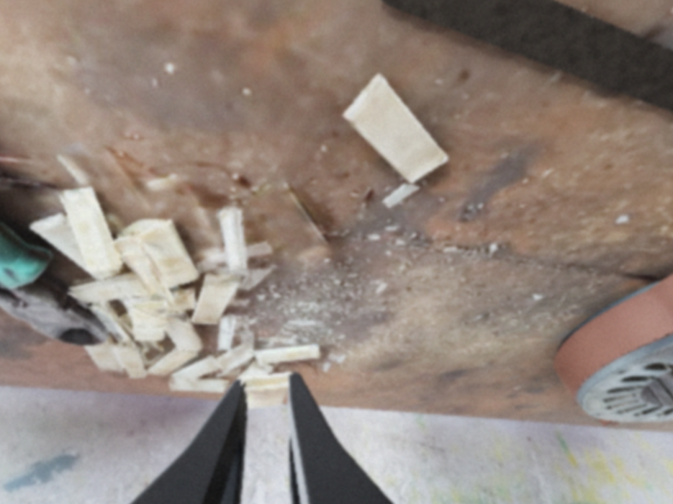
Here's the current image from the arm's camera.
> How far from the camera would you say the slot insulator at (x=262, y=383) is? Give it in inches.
Close to 3.9 inches.
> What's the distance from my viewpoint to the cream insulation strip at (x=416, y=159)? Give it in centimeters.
Looks like 12.0 centimeters.
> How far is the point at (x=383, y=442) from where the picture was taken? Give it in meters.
About 0.355 meters from the camera.
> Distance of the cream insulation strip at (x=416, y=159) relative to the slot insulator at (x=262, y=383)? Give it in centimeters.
Estimated: 8.7 centimeters.
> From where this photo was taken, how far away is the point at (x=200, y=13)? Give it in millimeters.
That's 82 millimeters.
